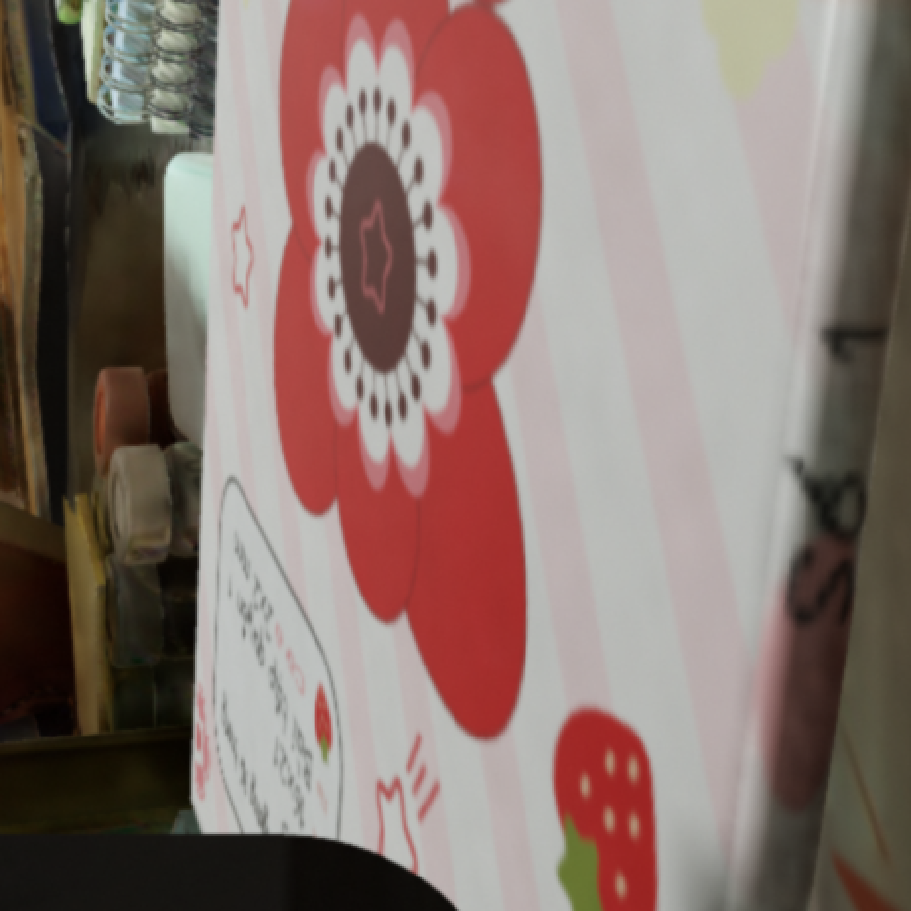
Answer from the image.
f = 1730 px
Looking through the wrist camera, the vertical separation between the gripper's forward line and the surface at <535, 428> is 0.8 inches up.
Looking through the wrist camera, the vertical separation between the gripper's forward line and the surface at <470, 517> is 0.4 inches up.
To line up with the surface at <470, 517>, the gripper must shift right.
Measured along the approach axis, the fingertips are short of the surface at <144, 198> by 15.3 inches.
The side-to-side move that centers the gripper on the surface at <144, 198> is 2.0 inches left.
